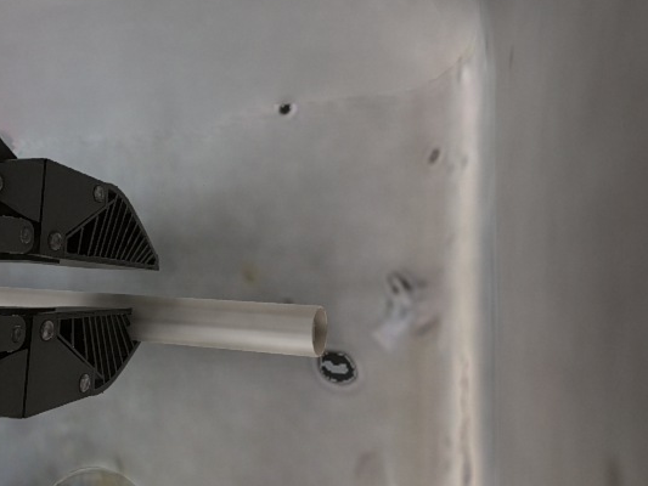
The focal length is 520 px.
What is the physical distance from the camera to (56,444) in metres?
0.216

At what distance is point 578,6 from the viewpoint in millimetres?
75

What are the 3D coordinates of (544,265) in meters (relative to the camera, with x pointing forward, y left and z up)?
(0.095, -0.040, -0.004)

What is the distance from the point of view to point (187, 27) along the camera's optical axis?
216 millimetres

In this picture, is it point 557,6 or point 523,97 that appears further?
point 523,97

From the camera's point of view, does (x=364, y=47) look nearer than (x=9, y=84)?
Yes

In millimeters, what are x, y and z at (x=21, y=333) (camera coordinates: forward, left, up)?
(117, 69, -21)

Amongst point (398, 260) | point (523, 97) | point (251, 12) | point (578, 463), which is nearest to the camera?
point (578, 463)

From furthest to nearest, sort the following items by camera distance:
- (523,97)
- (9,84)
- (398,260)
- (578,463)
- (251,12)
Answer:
(9,84)
(251,12)
(398,260)
(523,97)
(578,463)

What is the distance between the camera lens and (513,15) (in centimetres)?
12.1

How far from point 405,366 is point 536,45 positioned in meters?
0.114

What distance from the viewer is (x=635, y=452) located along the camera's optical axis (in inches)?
2.21

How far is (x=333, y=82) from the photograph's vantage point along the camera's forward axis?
0.198 meters

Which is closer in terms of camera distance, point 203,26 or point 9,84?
point 203,26

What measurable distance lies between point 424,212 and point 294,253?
0.051 metres

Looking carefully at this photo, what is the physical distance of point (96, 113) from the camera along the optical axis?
0.739 feet

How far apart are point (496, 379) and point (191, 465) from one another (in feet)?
0.404

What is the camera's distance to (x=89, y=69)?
227mm

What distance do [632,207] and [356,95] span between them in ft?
0.489

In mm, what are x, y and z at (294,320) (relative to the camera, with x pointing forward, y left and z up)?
(155, 9, -23)

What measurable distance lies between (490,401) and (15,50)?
0.250 metres

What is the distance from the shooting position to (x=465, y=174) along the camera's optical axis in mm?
169

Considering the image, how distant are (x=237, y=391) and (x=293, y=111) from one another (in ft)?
0.362
